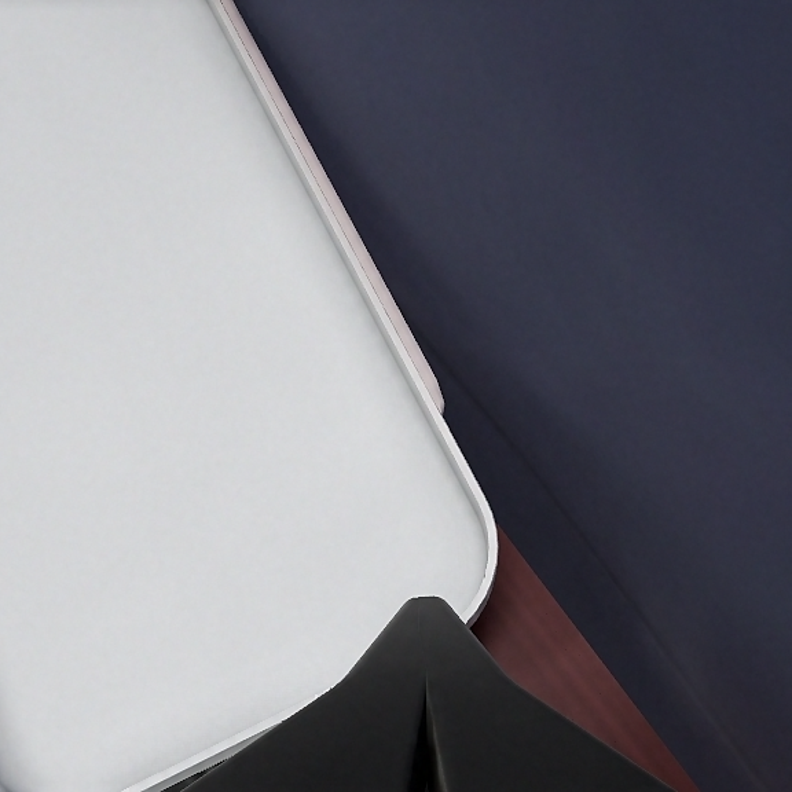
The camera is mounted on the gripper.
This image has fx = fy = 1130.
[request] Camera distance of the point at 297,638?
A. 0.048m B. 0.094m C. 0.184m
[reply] C
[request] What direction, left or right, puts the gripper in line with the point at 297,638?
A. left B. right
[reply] A
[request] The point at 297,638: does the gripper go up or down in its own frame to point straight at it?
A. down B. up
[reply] A
